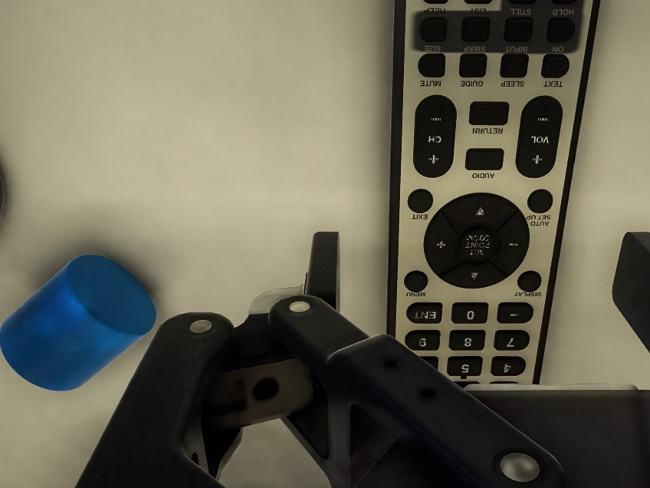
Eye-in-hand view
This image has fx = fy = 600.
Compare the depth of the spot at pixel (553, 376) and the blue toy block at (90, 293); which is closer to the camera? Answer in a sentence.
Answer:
Of the spot at pixel (553, 376) and the blue toy block at (90, 293), nearest the camera position is the blue toy block at (90, 293).
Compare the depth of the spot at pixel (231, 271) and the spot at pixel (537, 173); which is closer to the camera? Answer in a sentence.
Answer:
Of the spot at pixel (231, 271) and the spot at pixel (537, 173), nearest the camera position is the spot at pixel (537, 173).
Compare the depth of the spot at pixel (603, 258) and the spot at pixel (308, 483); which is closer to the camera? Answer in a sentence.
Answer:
Of the spot at pixel (603, 258) and the spot at pixel (308, 483), nearest the camera position is the spot at pixel (603, 258).
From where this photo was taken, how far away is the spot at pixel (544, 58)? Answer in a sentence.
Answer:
The range from the camera to the spot at pixel (544, 58) is 14.6 centimeters.
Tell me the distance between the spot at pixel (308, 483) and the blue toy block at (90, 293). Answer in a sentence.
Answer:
In the real scene, the spot at pixel (308, 483) and the blue toy block at (90, 293) are separated by 11.8 centimeters, point to point.
